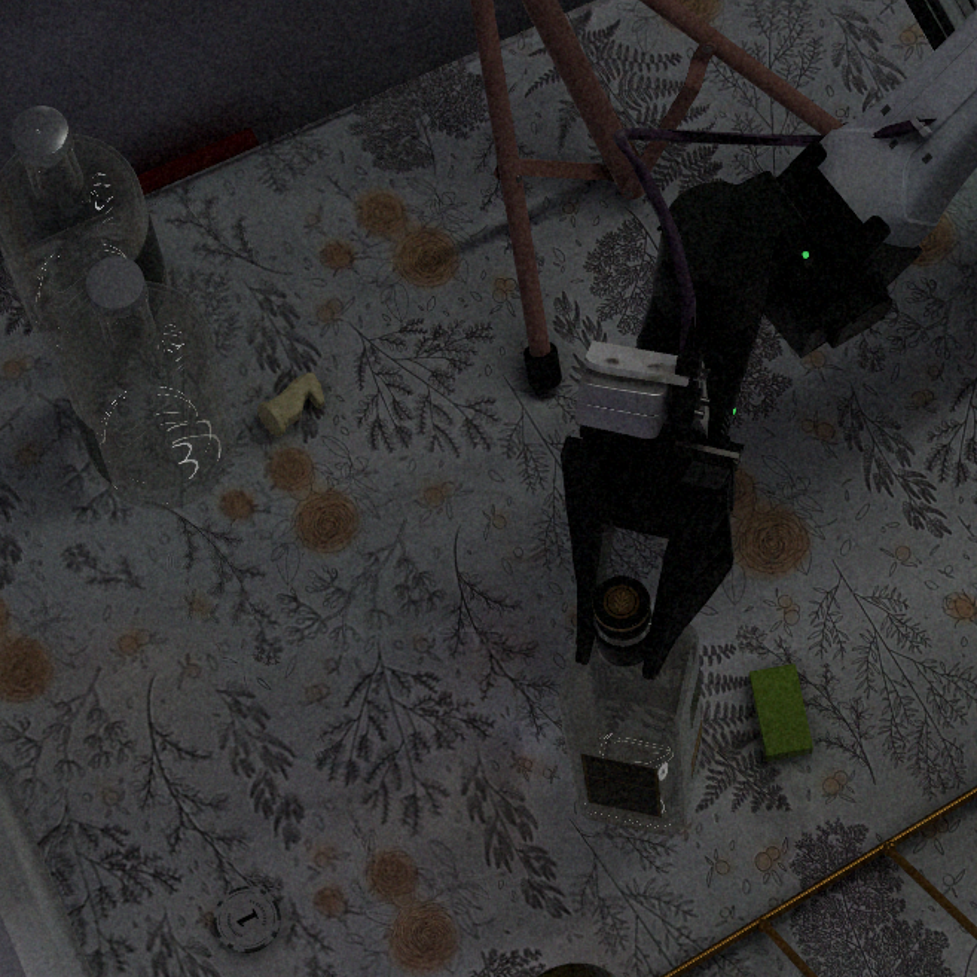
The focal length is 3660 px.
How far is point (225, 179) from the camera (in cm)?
227.9
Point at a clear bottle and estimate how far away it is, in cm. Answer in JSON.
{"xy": [128, 402], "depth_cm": 206.5}
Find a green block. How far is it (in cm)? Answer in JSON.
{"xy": [785, 726], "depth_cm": 212.3}
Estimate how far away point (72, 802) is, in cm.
214.2
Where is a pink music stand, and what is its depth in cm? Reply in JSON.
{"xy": [540, 2], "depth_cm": 208.8}
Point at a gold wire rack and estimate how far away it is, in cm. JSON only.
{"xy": [930, 818], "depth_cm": 209.5}
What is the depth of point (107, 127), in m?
2.253
